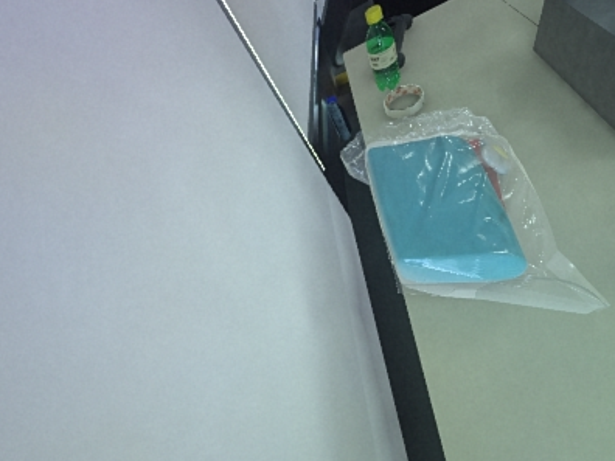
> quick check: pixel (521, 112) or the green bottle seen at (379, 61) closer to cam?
From the camera's viewpoint, the closer of pixel (521, 112) and the green bottle seen at (379, 61) is pixel (521, 112).
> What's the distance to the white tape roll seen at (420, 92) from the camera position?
The white tape roll seen at (420, 92) lies at roughly 0.512 m from the camera.
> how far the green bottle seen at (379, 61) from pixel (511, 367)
The straight-line distance between the green bottle seen at (379, 61) and pixel (511, 367) is 0.588 m.
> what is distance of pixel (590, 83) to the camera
Pixel (590, 83) appears at a camera distance of 0.317 m.
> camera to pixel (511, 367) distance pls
In this image, the depth of pixel (511, 367) is roughly 0.254 m.
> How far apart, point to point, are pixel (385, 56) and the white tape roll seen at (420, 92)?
In the real scene, pixel (385, 56) and the white tape roll seen at (420, 92) are separated by 0.104 m, point to point.
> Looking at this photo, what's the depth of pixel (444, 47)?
Pixel (444, 47) sits 0.558 m from the camera.
